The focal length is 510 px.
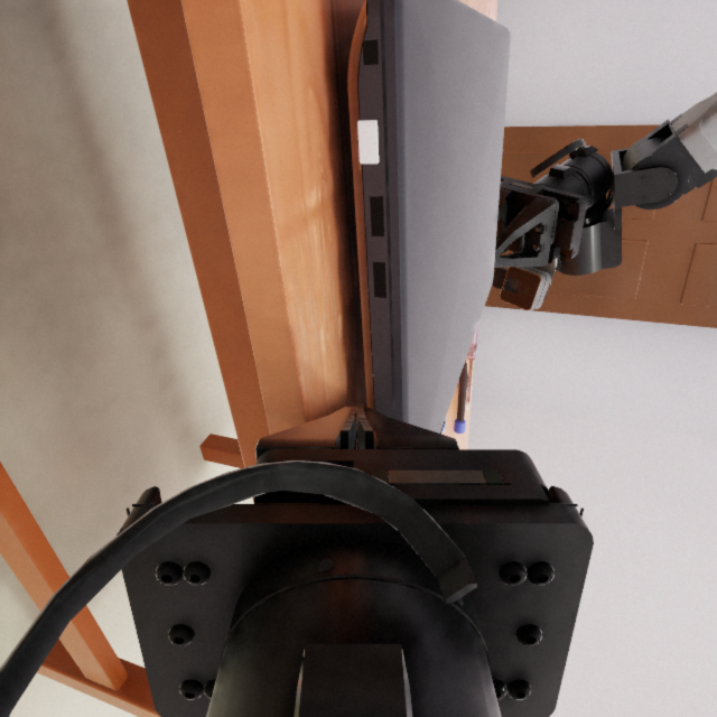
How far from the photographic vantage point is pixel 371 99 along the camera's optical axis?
152mm

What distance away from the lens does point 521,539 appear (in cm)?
10.9

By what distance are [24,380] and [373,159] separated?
0.548 meters

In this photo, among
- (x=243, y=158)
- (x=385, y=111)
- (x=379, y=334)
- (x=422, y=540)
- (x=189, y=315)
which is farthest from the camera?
(x=189, y=315)

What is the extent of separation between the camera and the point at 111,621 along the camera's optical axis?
0.732 meters

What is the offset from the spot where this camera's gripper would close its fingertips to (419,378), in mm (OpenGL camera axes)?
(26, 17, -5)

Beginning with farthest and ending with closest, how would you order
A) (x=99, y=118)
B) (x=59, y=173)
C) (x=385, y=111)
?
(x=99, y=118), (x=59, y=173), (x=385, y=111)

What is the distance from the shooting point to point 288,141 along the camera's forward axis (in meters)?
0.140

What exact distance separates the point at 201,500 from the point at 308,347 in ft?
0.309

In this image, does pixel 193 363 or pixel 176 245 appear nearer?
pixel 176 245

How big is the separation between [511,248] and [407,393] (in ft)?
1.309

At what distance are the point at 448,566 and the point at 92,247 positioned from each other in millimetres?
648

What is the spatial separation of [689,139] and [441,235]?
15.95 inches

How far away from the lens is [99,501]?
0.681 metres

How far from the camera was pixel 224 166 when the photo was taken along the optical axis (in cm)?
13.5

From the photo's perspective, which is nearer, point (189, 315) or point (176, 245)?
point (176, 245)

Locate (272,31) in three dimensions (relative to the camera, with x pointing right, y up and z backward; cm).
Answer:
(-2.1, 8.0, -12.6)

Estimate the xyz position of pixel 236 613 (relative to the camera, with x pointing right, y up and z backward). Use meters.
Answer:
(-0.026, -0.054, -0.109)

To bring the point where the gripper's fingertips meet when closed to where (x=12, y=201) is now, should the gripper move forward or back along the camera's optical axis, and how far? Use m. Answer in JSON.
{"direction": "forward", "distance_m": 0.308}

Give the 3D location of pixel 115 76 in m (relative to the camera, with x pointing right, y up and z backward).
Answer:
(-0.293, 0.340, -0.618)

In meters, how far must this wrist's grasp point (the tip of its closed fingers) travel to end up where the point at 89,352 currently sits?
0.539

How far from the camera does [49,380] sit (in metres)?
0.587

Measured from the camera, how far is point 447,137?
214 millimetres

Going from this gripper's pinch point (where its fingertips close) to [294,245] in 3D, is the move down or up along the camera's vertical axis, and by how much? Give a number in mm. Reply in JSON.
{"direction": "up", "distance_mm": 58}

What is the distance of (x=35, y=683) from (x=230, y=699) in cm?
73.4

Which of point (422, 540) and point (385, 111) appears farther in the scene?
point (385, 111)

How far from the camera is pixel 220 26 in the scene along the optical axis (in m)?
0.117
